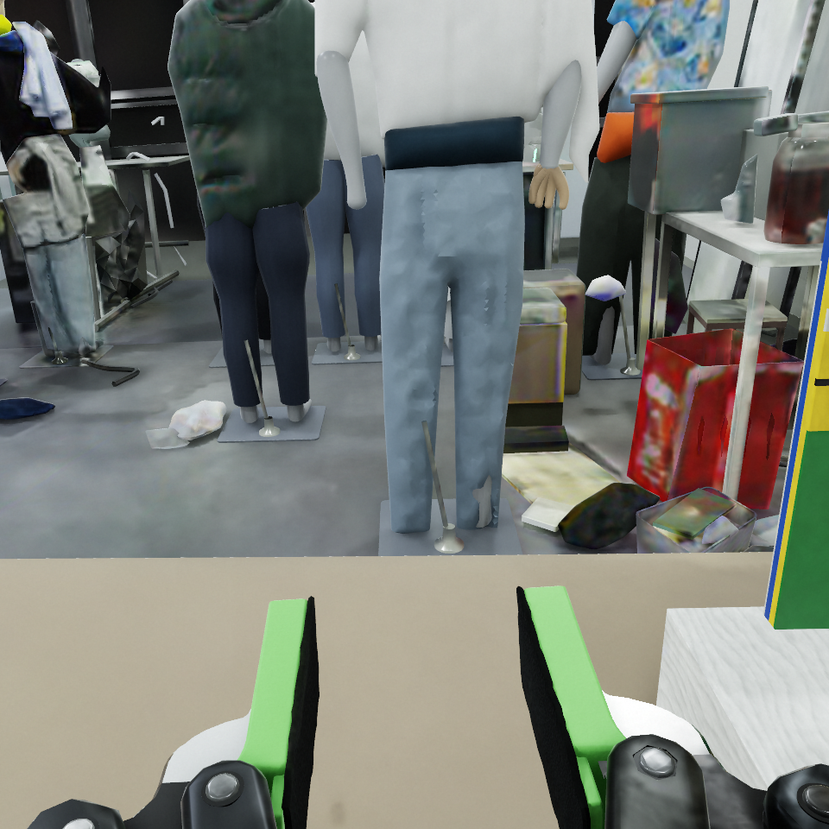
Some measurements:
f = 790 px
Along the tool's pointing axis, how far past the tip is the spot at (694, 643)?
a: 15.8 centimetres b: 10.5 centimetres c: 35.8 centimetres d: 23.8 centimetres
b: 10.5 centimetres
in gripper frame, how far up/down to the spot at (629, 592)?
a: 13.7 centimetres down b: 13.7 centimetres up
a: 13.7 centimetres down
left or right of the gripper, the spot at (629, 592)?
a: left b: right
b: right
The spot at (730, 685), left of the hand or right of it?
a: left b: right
b: right
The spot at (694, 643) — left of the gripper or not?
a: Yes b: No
b: No
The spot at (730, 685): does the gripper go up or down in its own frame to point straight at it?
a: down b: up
a: down
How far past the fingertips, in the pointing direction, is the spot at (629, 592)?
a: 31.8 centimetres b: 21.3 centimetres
b: 21.3 centimetres
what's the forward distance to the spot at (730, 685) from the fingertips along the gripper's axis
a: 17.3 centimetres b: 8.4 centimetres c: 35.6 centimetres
b: 8.4 centimetres
